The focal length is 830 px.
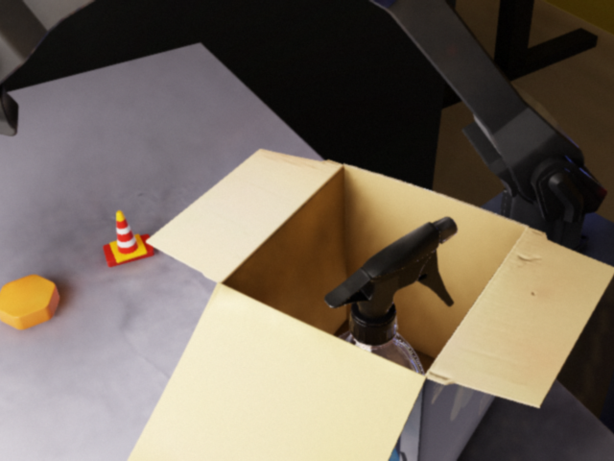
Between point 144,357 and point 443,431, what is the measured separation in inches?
10.42

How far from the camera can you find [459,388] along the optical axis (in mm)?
513

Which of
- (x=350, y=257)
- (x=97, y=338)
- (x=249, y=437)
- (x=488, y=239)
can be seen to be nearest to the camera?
(x=249, y=437)

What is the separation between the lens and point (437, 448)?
0.520m

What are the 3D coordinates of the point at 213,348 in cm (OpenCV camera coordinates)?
(-5.5, 6.9, 48.5)

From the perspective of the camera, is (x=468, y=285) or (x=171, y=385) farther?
(x=468, y=285)

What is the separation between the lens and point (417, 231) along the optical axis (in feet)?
1.642

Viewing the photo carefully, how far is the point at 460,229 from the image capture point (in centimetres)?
56.2

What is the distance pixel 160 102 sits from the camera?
964mm

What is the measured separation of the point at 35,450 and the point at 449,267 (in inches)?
12.94

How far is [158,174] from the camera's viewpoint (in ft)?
2.811

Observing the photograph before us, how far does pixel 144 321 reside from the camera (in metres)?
0.699

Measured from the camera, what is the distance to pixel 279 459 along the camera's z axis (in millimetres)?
449

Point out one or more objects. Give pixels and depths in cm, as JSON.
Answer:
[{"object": "orange block", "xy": [21, 303], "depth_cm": 70.0}, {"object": "toy traffic cone", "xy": [134, 244], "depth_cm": 75.0}, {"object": "red block", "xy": [106, 250], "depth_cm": 75.9}]

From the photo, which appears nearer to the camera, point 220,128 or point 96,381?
point 96,381

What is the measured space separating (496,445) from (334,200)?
0.209 metres

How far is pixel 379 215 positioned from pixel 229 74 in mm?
469

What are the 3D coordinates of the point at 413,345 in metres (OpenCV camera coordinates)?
(0.085, 0.091, 0.654)
